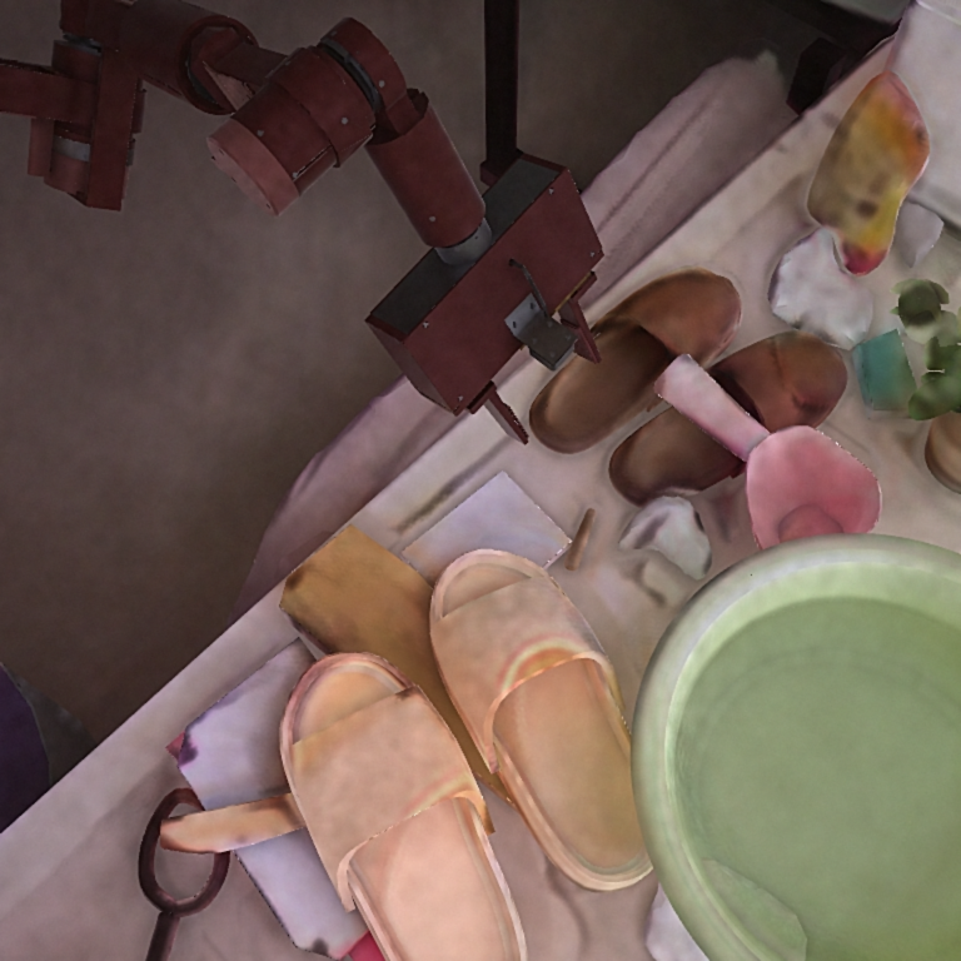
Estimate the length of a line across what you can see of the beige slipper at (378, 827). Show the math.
Real span: about 11.9 cm
Edges: (319, 854), (477, 785)
Span in pixels = sqrt((477 - 319)^2 + (854 - 785)^2) = 172 px
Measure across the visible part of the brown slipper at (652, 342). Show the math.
Real span: about 25.3 cm
Edges: (534, 435), (731, 281)
Span in pixels = sqrt((731 - 534)^2 + (435 - 281)^2) = 250 px
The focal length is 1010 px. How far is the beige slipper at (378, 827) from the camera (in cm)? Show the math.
Depth = focal length * real span / span in pixels = 1010 * 11.9 / 172 = 69.9 cm
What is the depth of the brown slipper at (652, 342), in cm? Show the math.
Depth = focal length * real span / span in pixels = 1010 * 25.3 / 250 = 102.2 cm
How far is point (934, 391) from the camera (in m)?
0.806
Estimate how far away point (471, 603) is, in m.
0.790
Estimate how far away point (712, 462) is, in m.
0.937
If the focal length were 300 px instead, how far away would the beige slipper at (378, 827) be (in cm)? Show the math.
Depth = focal length * real span / span in pixels = 300 * 11.9 / 172 = 20.8 cm
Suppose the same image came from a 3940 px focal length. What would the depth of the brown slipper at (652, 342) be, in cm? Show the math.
Depth = focal length * real span / span in pixels = 3940 * 25.3 / 250 = 398.7 cm
